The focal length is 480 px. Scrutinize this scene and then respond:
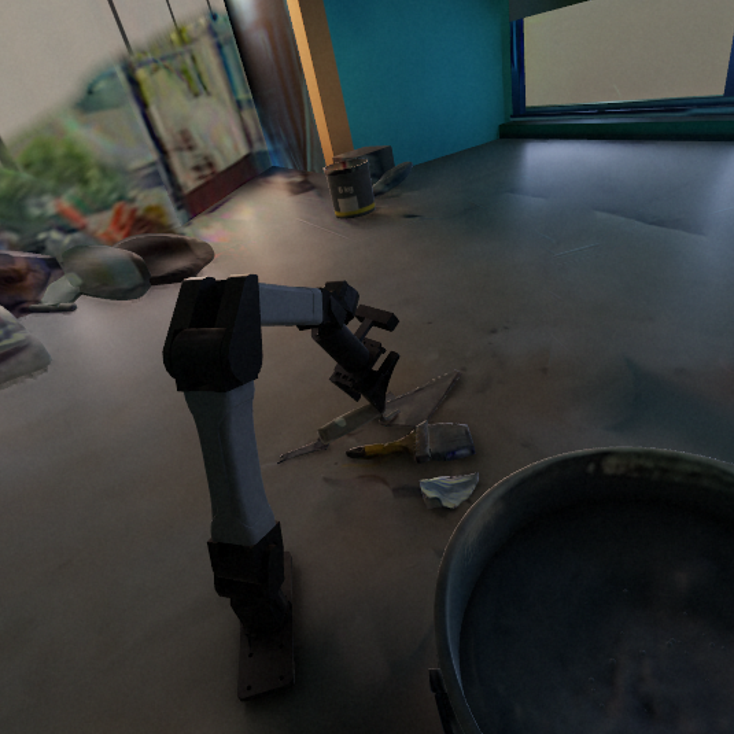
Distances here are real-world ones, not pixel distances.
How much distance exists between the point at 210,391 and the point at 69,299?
1954 millimetres

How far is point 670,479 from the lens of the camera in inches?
15.31

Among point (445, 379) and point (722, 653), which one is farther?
point (445, 379)

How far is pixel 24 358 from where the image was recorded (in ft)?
5.23

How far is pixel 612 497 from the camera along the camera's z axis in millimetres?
418

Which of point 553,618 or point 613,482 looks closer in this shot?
point 553,618

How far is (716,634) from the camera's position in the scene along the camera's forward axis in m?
0.31

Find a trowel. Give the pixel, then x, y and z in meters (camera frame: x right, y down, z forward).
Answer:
(428,402), at (0.130, 0.076, 1.002)

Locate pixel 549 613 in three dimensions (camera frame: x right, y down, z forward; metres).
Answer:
(0.136, 0.185, 0.348)

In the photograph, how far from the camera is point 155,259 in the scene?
2419mm

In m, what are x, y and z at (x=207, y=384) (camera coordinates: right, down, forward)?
(-0.186, 0.022, 0.580)

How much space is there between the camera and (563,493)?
0.42 meters

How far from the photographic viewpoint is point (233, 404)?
1.807 ft

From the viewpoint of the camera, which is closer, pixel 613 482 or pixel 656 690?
pixel 656 690

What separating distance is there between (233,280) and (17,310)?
2051 millimetres

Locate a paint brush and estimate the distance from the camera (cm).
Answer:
[457,436], 87.6 cm

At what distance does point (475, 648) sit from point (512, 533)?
0.11 m

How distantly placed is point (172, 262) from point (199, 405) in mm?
2008

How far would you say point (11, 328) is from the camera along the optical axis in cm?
177.9
